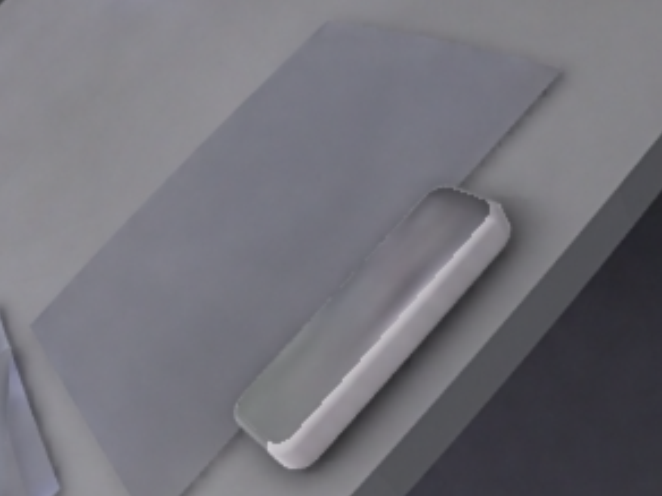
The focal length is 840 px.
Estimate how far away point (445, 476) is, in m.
1.160
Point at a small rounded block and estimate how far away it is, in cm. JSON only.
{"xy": [282, 417], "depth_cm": 31.7}
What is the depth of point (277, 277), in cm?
39.7
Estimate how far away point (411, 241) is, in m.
0.337
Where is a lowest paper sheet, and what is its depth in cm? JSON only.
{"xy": [39, 463], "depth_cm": 41.2}
